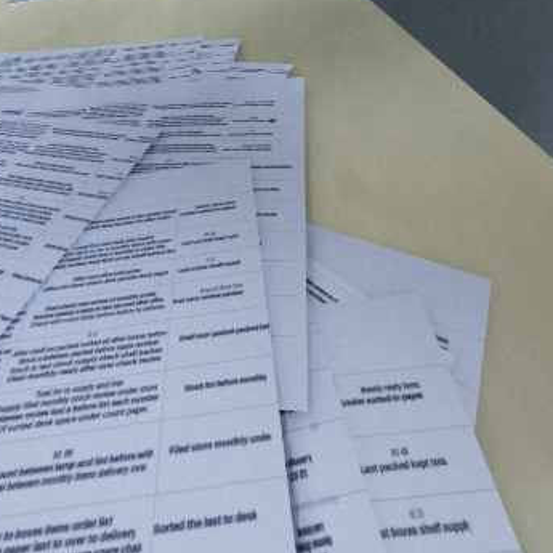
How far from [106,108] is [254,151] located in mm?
116

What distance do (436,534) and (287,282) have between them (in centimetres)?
8.1

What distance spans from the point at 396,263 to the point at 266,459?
88 mm

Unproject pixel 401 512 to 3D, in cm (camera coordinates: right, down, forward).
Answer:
(3.2, 5.6, 13.7)

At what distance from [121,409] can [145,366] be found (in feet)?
0.045

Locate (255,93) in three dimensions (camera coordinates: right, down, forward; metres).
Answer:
(-0.015, -0.124, 0.248)

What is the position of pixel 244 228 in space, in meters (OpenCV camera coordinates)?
(-0.015, -0.026, 0.182)

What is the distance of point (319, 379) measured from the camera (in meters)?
0.154

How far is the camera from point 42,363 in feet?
0.509

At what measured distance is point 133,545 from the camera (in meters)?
0.128

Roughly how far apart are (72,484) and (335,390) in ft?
0.266

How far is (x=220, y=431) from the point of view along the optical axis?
0.140 meters

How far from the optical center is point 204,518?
0.130m

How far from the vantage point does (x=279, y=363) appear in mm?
153

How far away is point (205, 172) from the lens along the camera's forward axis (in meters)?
0.204

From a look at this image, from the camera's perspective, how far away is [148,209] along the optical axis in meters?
0.193

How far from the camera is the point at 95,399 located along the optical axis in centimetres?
14.7

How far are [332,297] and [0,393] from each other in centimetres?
11.9
